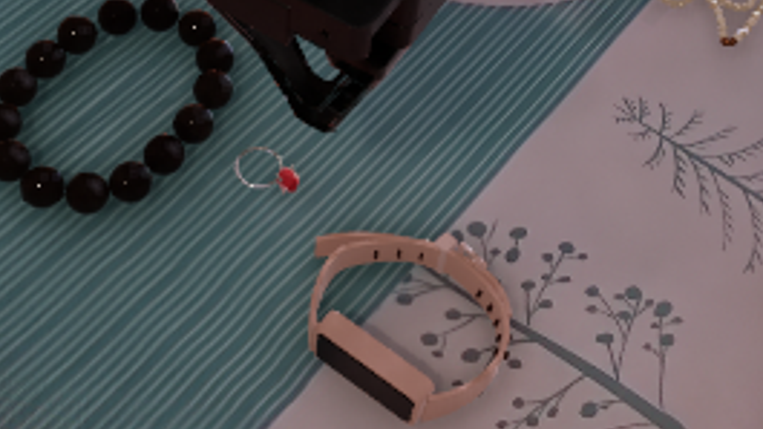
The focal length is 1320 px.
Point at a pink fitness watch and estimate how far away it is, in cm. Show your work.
Position in the image: (349, 344)
Edges: (308, 329), (508, 329)
Span in pixels = 508 - 308 = 200 px
Real span ≈ 7.0 cm
Distance = focal length × real span / span in pixels = 1320 × 7.0 / 200 = 46.2 cm
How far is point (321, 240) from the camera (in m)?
0.469
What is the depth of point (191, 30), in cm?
51.6
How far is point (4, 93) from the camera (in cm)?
48.8
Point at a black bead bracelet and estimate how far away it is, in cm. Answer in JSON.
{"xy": [208, 93], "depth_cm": 49.9}
